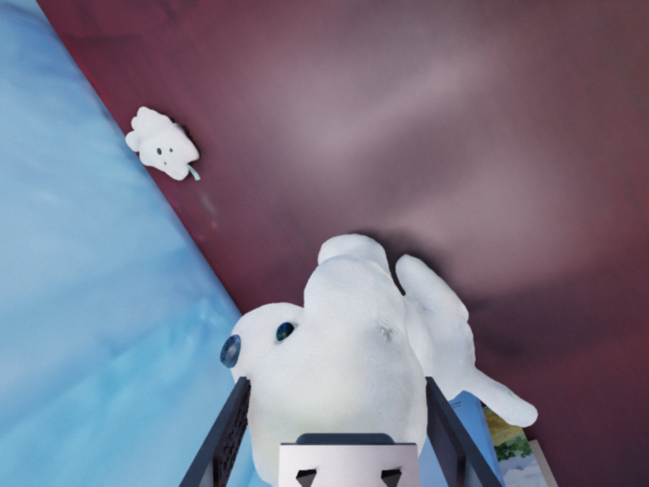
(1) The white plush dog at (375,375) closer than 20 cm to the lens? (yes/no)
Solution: Yes.
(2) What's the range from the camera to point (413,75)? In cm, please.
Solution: 31.8
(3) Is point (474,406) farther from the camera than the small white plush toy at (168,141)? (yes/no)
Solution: No.
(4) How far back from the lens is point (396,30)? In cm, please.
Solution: 31.1
